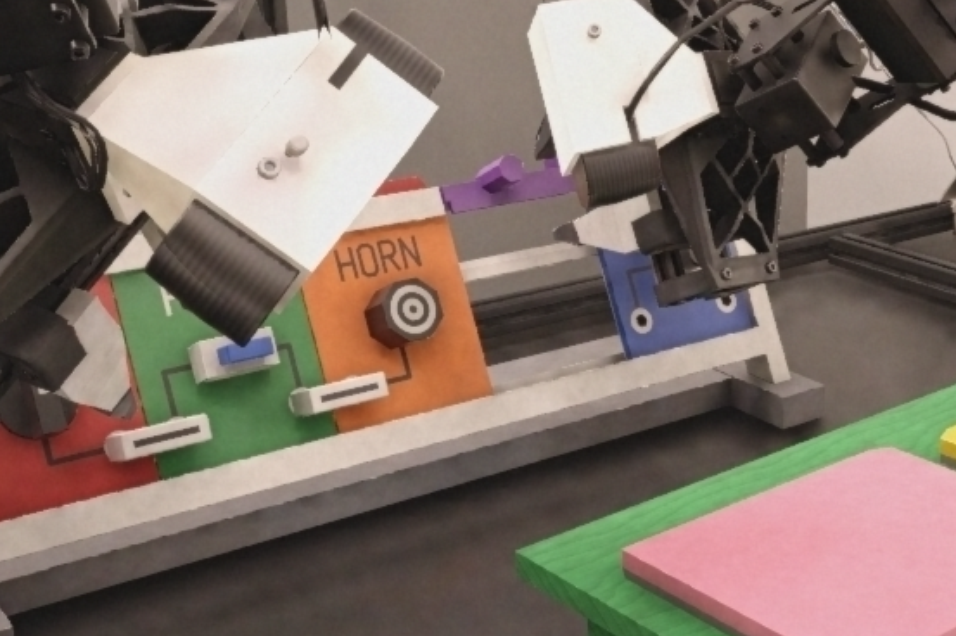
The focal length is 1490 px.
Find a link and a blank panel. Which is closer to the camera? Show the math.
Link: at (191, 432), depth ~ 60.5 cm
Blank panel: at (934, 574), depth ~ 35.9 cm
Comparison: 35.9 < 60.5
Closer: blank panel
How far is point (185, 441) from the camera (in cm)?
60.4
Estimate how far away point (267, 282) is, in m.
0.328
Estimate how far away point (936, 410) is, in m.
0.482
